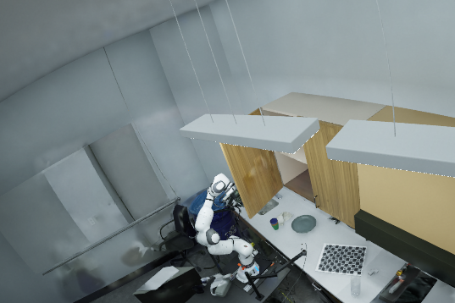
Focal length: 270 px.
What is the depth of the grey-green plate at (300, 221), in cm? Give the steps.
True span ≈ 24.4 cm
Edge pixels: (291, 224), (316, 224)
Apparent span = 316 - 291 = 25 px
Depth = focal length × true span / apparent span = 270 × 24.4 / 25 = 263.5 cm
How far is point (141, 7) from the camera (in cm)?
154.0
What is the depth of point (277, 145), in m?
0.96
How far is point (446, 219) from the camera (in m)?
0.95
